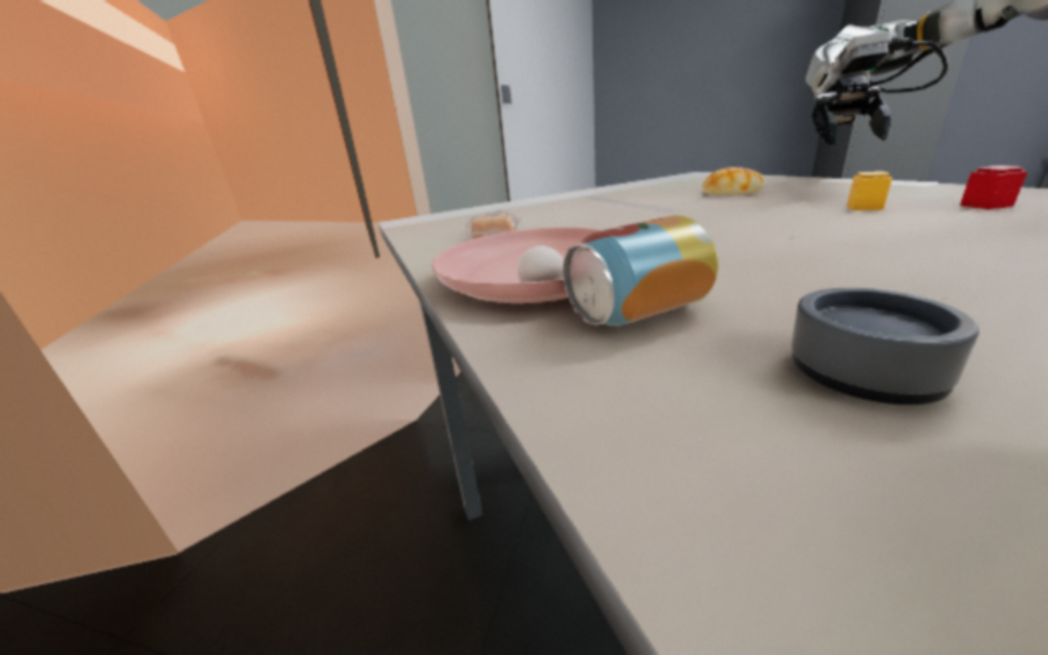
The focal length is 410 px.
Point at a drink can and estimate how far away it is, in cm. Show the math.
Pixel: (595, 289)
Edge pixels: (565, 287), (716, 255)
Size in pixels = sqrt((716 - 565)^2 + (287 - 255)^2) = 154 px
Real size ≈ 10.3 cm
Depth = focal length * real size / size in pixels = 410 * 10.3 / 154 = 27.4 cm
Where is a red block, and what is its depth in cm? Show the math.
Pixel: (998, 182)
Edge pixels: (993, 167), (993, 209)
Size in pixels = 209 - 167 = 42 px
Real size ≈ 4.7 cm
Depth = focal length * real size / size in pixels = 410 * 4.7 / 42 = 45.9 cm
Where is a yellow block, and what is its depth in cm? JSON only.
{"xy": [871, 184], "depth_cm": 50.6}
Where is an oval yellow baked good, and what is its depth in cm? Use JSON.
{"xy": [722, 177], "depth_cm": 69.5}
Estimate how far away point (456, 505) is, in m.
1.159
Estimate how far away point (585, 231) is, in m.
0.458
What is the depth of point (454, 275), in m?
0.404
